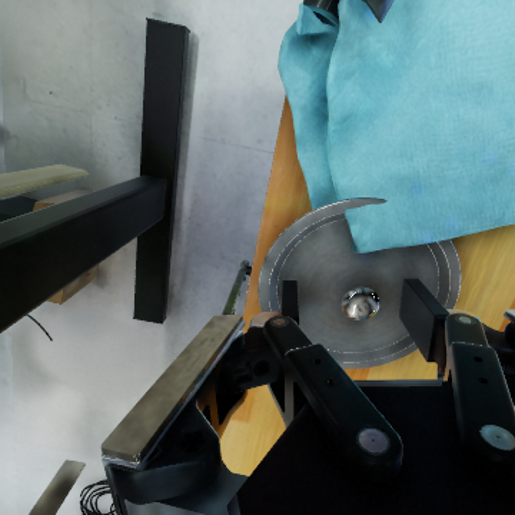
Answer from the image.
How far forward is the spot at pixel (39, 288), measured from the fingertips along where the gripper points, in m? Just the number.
0.170
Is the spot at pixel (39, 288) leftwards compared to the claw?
Yes.
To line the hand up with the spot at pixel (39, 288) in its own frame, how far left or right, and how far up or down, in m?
0.283 left, then 0.078 down
